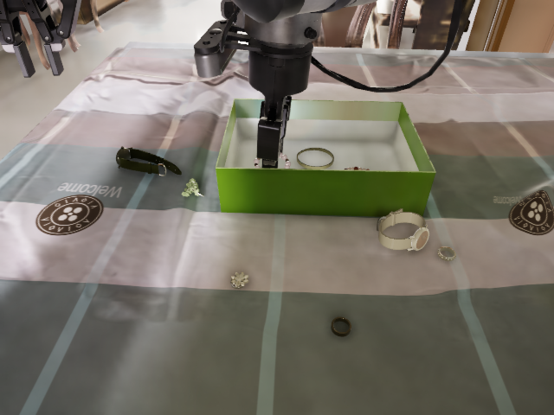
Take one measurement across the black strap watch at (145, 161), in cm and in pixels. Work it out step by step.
Real size: about 9.4 cm
Edge pixels: (116, 156), (177, 167)
Size in the image = sqrt((177 - 116)^2 + (167 - 156)^2) = 62 px
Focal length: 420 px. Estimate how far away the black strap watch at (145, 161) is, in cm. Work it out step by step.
Distance from the camera = focal length * real size / size in the image = 420 * 9.4 / 62 = 63.7 cm
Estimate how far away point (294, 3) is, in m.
0.317
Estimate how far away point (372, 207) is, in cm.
55.3
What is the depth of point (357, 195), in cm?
54.1
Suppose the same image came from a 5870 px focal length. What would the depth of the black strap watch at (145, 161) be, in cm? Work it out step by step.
Distance from the camera = focal length * real size / size in the image = 5870 * 9.4 / 62 = 890.0 cm
